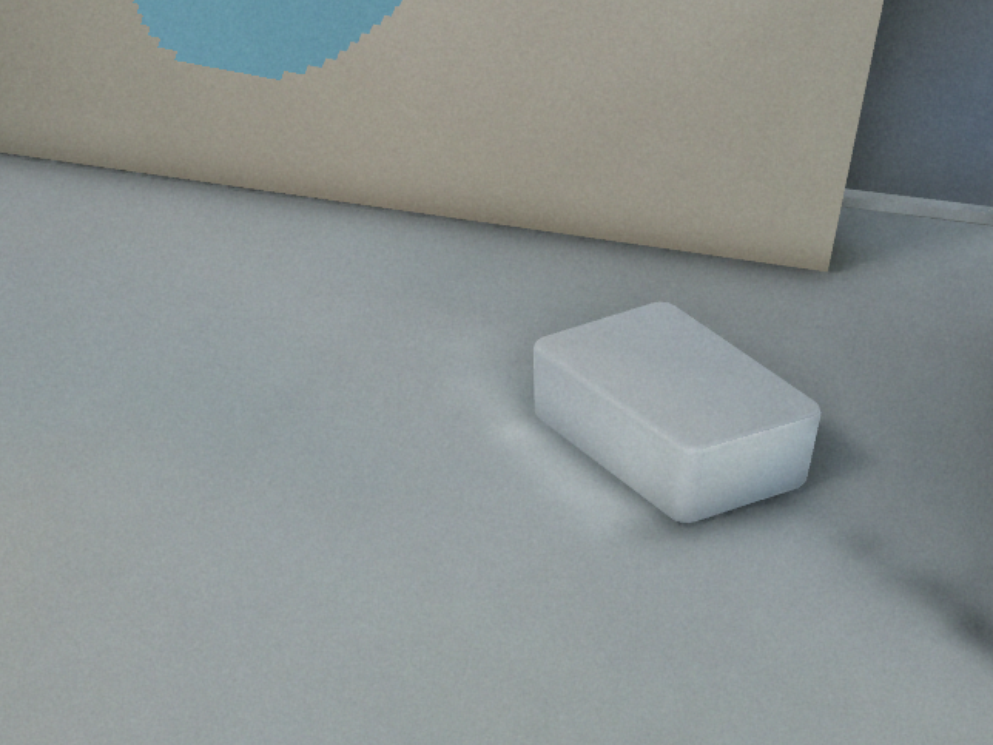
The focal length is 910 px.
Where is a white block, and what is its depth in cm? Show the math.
Position in the image: (614, 370)
Opposite edges: (558, 333), (788, 490)
Size in pixels = √((788 - 558)² + (490 - 333)²) = 278 px
True size ≈ 4.3 cm
Depth = focal length · true size / size in pixels = 910 · 4.3 / 278 = 14.1 cm
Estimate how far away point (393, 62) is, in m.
0.19
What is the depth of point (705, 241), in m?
0.20
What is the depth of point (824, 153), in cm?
18.0
